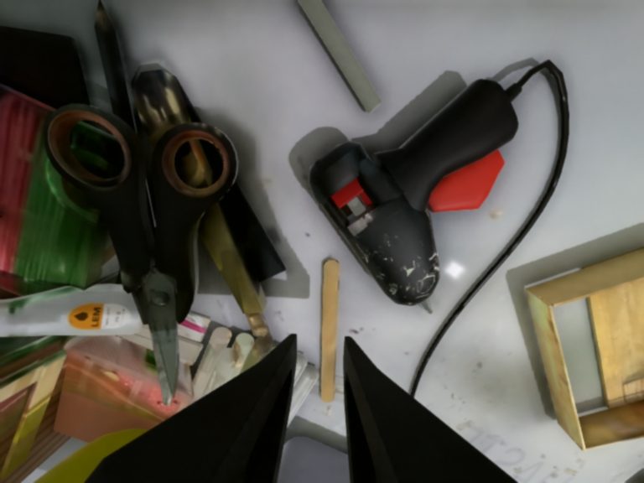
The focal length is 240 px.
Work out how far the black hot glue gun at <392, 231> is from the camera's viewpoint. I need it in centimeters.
That's 10.4 centimeters.

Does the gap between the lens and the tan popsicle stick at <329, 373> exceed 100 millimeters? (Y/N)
Y

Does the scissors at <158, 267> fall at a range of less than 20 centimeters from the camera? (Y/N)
Y

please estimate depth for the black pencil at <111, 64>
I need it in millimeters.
I'd say 102 millimeters.

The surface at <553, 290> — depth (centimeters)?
Roughly 12.0 centimeters.

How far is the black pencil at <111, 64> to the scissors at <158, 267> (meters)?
Looks like 0.089 meters.

